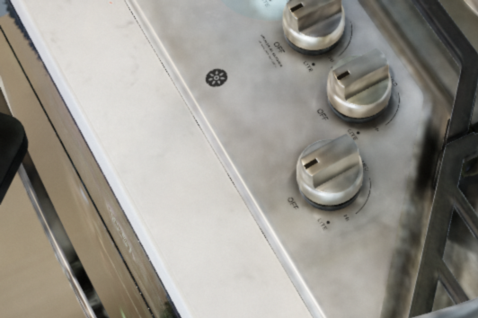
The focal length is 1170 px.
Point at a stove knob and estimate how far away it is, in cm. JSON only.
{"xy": [354, 95], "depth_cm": 77.0}
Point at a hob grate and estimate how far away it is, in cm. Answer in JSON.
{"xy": [452, 38], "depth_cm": 78.4}
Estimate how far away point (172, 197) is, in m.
0.77
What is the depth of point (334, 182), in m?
0.74
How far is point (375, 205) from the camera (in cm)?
76.2
